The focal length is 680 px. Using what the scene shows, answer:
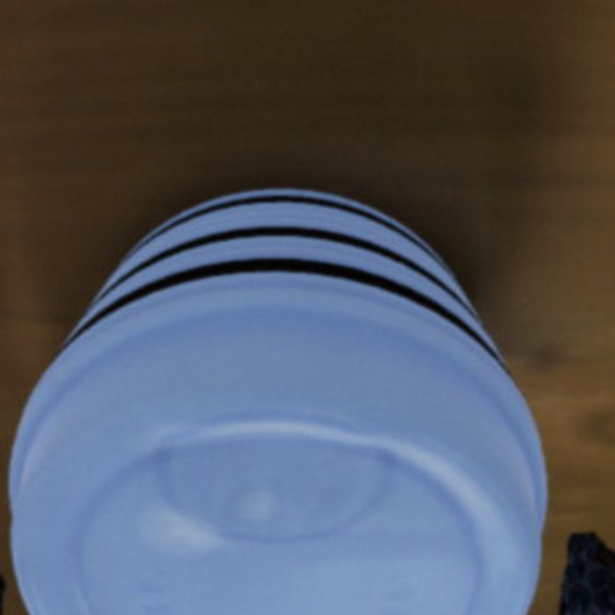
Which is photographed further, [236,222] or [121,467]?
[236,222]

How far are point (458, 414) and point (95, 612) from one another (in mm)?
59

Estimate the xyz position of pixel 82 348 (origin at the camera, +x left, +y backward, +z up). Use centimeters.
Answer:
(2.8, -8.2, -0.5)

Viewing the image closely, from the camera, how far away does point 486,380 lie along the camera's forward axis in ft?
0.271

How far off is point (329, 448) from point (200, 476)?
0.050ft

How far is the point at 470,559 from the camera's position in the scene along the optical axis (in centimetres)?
8.4

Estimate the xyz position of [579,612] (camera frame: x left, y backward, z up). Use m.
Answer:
(-0.041, -0.089, -0.046)

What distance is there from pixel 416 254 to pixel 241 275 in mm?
39

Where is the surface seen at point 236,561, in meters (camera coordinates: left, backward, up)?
(0.009, -0.083, -0.033)

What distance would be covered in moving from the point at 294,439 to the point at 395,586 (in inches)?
1.15

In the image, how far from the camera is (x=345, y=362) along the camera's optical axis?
7.3cm

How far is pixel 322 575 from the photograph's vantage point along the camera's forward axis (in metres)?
0.084

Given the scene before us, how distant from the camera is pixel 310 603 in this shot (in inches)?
3.41

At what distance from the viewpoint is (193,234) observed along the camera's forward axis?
0.342 ft

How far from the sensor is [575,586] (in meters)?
0.093

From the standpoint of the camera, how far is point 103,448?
71 millimetres

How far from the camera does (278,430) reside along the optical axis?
72 millimetres

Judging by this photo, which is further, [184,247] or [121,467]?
[184,247]

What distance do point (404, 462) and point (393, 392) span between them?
0.034 ft
